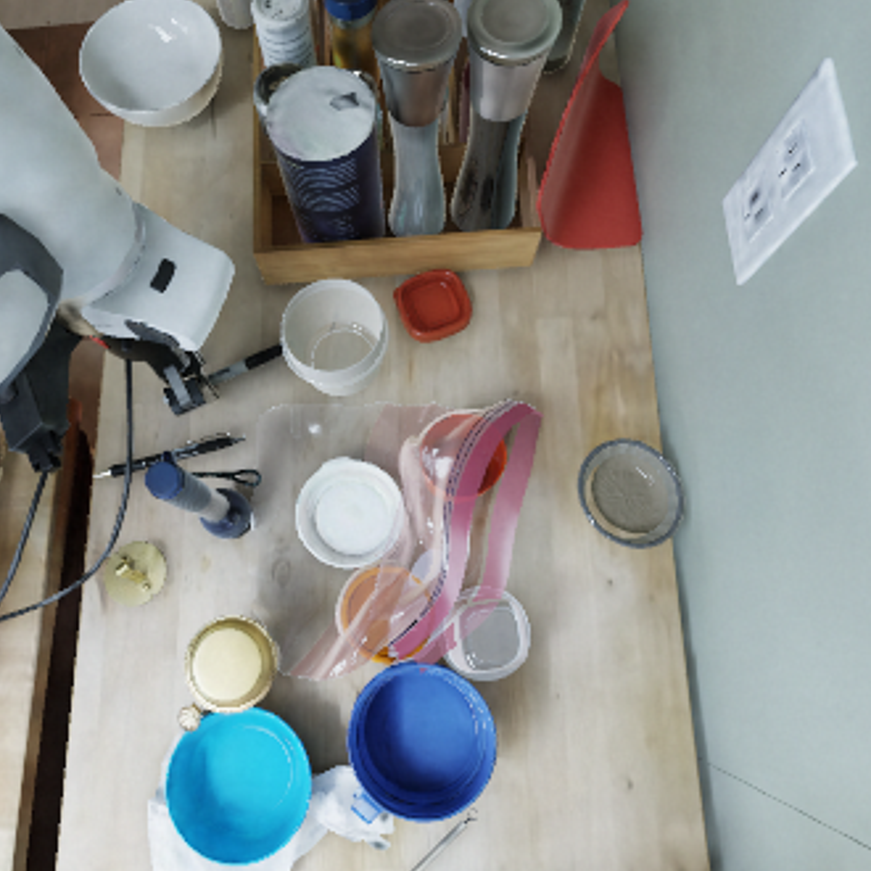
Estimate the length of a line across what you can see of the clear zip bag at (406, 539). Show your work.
Real span ≈ 23.4 cm
Opposite edges: (251, 543), (514, 537)
Span in pixels = √((514 − 251)² + (543 − 537)²) = 263 px
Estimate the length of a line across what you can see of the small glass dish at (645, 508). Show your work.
Real span ≈ 9.8 cm
Opposite edges: (588, 451), (672, 535)
Span in pixels = √((672 − 588)² + (535 − 451)²) = 119 px
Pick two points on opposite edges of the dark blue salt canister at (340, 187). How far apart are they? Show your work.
Real span ≈ 8.0 cm
Opposite edges: (288, 199), (380, 178)
Span in pixels = √((380 − 288)² + (199 − 178)²) = 94 px
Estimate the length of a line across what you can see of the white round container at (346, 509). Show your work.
Real span ≈ 9.6 cm
Opposite edges: (328, 564), (362, 462)
Span in pixels = √((362 − 328)² + (564 − 462)²) = 108 px
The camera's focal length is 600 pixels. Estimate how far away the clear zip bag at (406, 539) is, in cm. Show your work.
Distance = focal length × real span / span in pixels = 600 × 23.4 / 263 = 53.4 cm
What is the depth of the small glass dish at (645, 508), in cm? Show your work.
Distance = focal length × real span / span in pixels = 600 × 9.8 / 119 = 49.4 cm
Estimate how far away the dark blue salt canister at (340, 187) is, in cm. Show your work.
Distance = focal length × real span / span in pixels = 600 × 8.0 / 94 = 51.1 cm
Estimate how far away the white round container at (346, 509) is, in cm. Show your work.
Distance = focal length × real span / span in pixels = 600 × 9.6 / 108 = 53.3 cm
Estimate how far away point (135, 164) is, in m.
0.637
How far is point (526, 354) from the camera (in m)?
0.565
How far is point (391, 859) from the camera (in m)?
0.484
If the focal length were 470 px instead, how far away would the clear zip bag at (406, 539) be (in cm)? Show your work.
Distance = focal length × real span / span in pixels = 470 × 23.4 / 263 = 41.8 cm
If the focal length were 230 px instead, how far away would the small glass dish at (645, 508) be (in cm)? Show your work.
Distance = focal length × real span / span in pixels = 230 × 9.8 / 119 = 18.9 cm
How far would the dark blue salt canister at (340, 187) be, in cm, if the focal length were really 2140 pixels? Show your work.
Distance = focal length × real span / span in pixels = 2140 × 8.0 / 94 = 182.1 cm
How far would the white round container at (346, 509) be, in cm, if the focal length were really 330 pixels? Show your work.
Distance = focal length × real span / span in pixels = 330 × 9.6 / 108 = 29.3 cm
